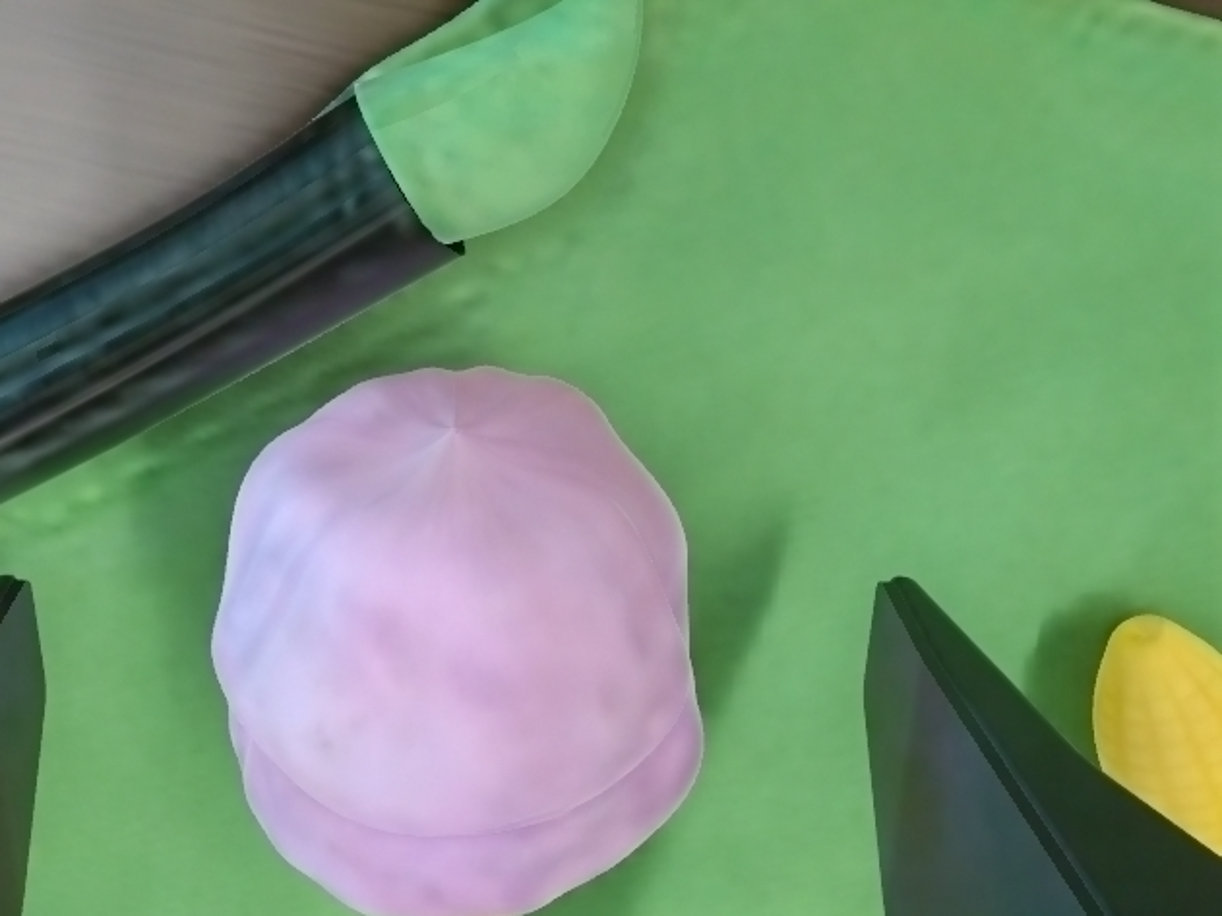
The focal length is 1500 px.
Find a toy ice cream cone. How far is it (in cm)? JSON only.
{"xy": [403, 736], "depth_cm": 10.1}
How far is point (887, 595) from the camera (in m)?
0.122
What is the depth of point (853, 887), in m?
0.171
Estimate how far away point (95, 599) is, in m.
0.146
